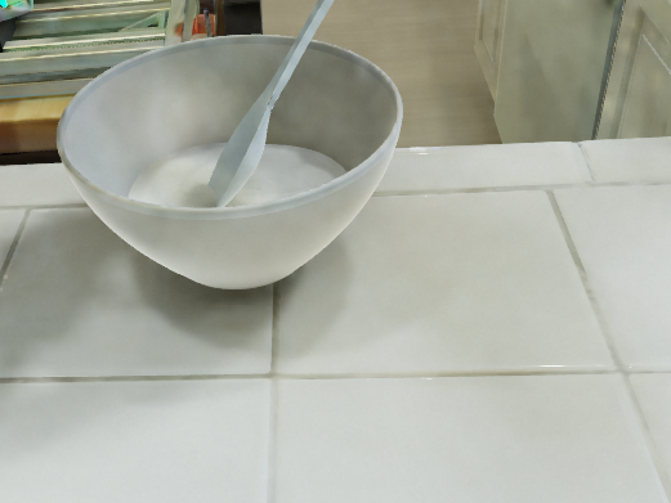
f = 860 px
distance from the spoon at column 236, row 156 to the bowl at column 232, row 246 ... 7cm
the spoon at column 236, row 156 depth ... 33cm
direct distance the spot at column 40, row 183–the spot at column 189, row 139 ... 8cm
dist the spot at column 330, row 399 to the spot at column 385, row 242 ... 8cm
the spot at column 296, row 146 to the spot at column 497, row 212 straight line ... 9cm
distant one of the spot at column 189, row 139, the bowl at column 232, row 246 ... the spot at column 189, row 139
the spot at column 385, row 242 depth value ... 34cm
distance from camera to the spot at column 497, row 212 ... 36cm
